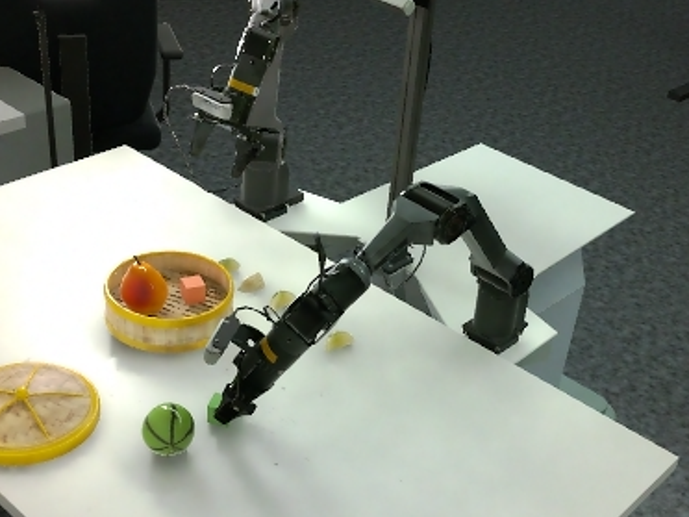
**Question:** checking depth order, the green toy watermelon located at (173, 436) or the orange pear located at (145, 284) nearer the camera? Tell me briefly.
**Answer:** It looks like the green toy watermelon is nearer.

**Question:** What's the length of the vector from the spot at pixel (271, 134) to the orange pear located at (145, 284)? Tell me briefly.
**Answer:** About 0.51 metres.

**Question:** Any idea how far the green toy watermelon located at (173, 436) is from the bamboo steamer lid located at (19, 421)? Tell me briefly.
**Answer:** It comes to 0.23 metres.

**Question:** I want to know how far the spot at pixel (273, 375) is from the camera. Tell me briefly.
**Answer:** Somewhere near 1.51 metres.

**Question:** Depth of the spot at pixel (73, 86) from the viewer? Tell me briefly.
**Answer:** It's 2.84 metres away.

